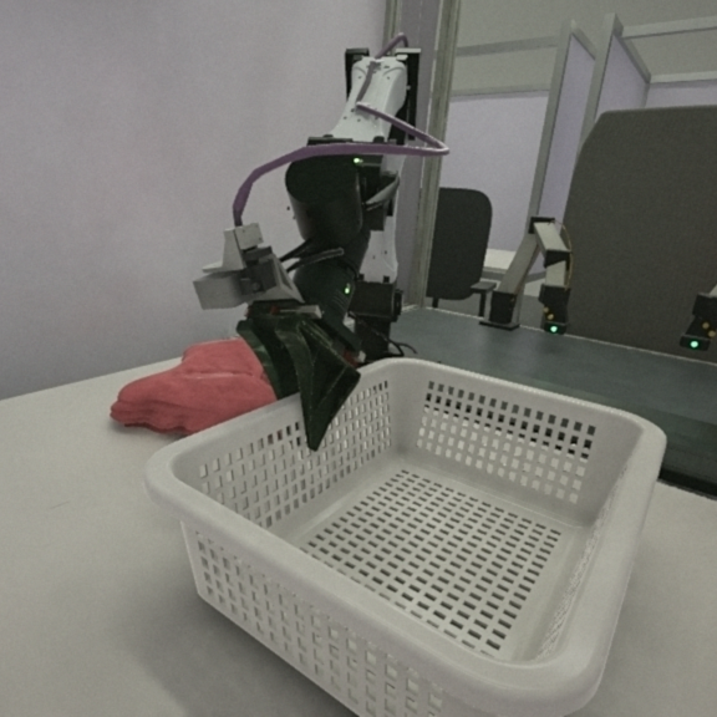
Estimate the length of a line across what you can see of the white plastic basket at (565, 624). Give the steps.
Real size ≈ 25.9 cm
Edges: (143, 475), (623, 596)
Apparent size = sqrt((623 - 143)^2 + (596 - 475)^2) = 495 px
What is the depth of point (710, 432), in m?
0.79
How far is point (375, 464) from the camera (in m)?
0.54
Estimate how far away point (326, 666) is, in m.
0.28
